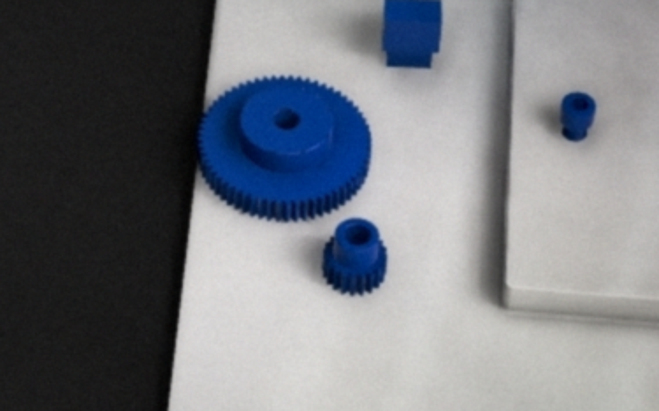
Operator: Tell me how far it is between the blue block at column 405, row 43 and the large blue disc at column 253, row 155. (Unit: m) Just the number.
Robot: 0.08
Operator: What's the range from the camera to the small blue gear at column 366, row 264? (Unit: m) Just the number.
Robot: 1.18
Operator: How far from the camera would you say the large blue disc at column 253, row 155 is? (Unit: m) Just the number.
Robot: 1.21
Operator: How far from the camera would you say the surface at column 510, row 264 is? (Unit: m) Just the number.
Robot: 1.18
Operator: Is the surface at column 503, row 108 nearer than 2 metres to the camera or not? Write 1 for yes and 0 for no.
Robot: 1
Operator: Give me the depth of the blue block at column 405, row 43. (Unit: m) Just the number.
Robot: 1.25
Operator: How far does the surface at column 60, row 352 sit from the small blue gear at column 366, row 264? (Unit: m) Just the number.
Robot: 0.11
